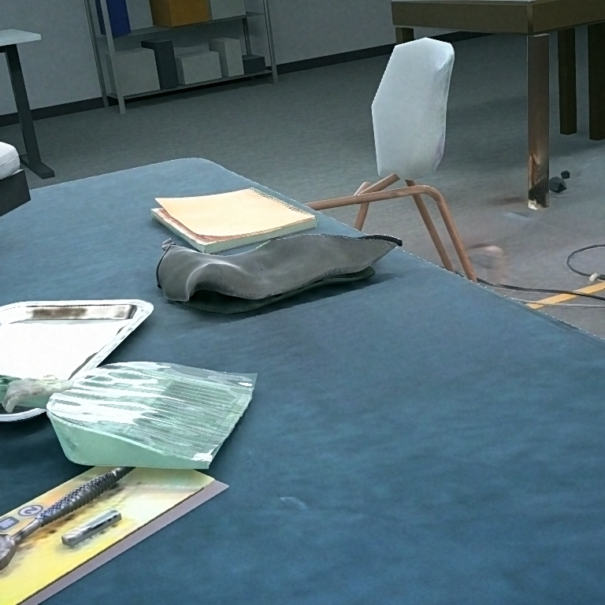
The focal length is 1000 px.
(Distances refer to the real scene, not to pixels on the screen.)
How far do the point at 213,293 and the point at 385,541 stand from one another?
46.9 centimetres

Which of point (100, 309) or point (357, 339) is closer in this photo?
point (357, 339)

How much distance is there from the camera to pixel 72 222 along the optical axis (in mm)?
1405

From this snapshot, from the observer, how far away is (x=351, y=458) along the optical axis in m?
0.702

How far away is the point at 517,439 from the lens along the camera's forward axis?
0.699 meters

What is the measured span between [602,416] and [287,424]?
0.231m

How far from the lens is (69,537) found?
62.8cm

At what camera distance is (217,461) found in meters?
0.720

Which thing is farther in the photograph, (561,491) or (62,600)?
(561,491)

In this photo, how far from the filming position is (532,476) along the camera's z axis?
2.141 ft

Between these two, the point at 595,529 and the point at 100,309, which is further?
the point at 100,309

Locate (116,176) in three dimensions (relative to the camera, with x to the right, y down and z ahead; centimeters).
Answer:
(-30.8, -20.7, 165.1)

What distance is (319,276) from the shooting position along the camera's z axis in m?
1.000

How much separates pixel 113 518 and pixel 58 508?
0.037m

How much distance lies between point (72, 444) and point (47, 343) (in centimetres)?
28.3

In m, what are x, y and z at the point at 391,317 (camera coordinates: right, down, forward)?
(0.083, 0.014, 0.938)

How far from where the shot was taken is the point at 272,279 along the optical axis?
39.83 inches
